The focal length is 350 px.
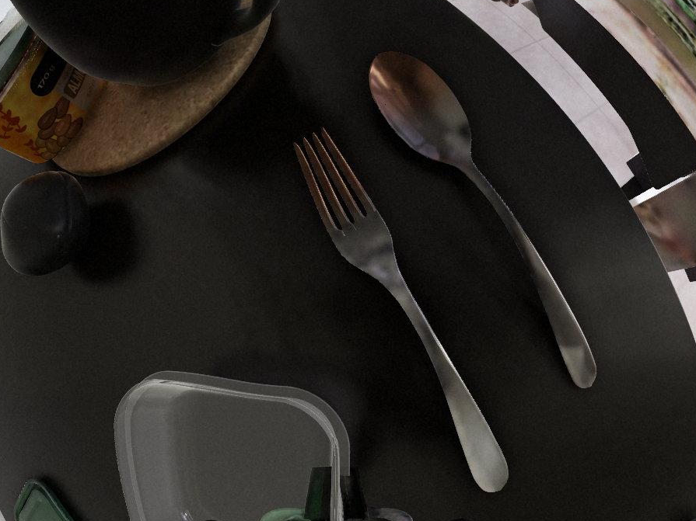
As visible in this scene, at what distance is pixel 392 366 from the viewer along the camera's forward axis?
133 millimetres

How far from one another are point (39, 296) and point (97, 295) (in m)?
0.06

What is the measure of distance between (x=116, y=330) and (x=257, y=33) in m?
0.17

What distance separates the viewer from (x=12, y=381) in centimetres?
15.2

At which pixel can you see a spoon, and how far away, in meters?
(406, 105), 0.145 meters

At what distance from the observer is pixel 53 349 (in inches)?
5.96

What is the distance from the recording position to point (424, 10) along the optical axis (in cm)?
15.9

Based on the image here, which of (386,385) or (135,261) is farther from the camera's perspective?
(135,261)

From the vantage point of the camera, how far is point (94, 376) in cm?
14.6

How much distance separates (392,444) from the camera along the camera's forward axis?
12.8cm

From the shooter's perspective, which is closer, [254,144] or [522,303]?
[522,303]

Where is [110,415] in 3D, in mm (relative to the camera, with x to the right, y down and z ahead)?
(-122, 80, 141)

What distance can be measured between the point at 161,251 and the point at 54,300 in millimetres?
87

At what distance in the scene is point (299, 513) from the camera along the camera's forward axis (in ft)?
0.26

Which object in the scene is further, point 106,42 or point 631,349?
point 631,349

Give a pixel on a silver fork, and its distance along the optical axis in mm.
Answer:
(372,247), 138 mm

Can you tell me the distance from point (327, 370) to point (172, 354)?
0.07m

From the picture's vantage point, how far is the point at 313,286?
5.55 inches

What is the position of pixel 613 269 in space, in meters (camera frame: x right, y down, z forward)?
(0.120, 0.002, 0.128)
